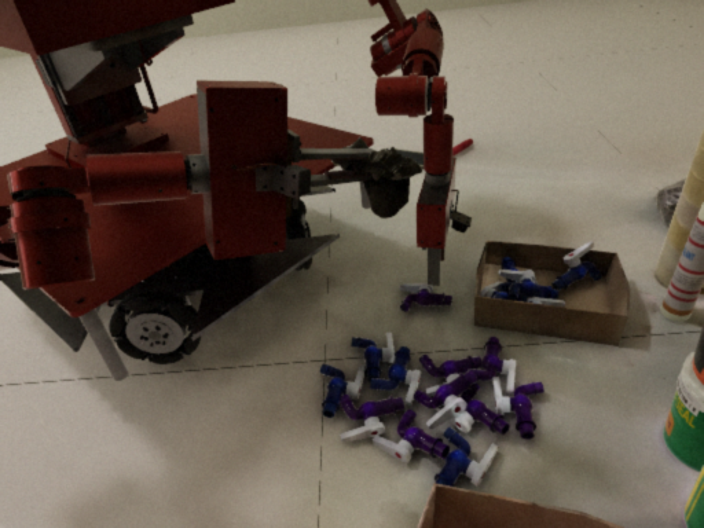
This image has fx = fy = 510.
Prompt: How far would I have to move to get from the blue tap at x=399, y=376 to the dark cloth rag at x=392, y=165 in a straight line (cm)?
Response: 37.8 centimeters

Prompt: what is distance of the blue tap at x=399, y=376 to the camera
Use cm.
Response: 79.0 centimeters

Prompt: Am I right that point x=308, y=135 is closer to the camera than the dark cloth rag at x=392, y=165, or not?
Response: No

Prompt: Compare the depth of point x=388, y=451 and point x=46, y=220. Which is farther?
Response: Point x=388, y=451

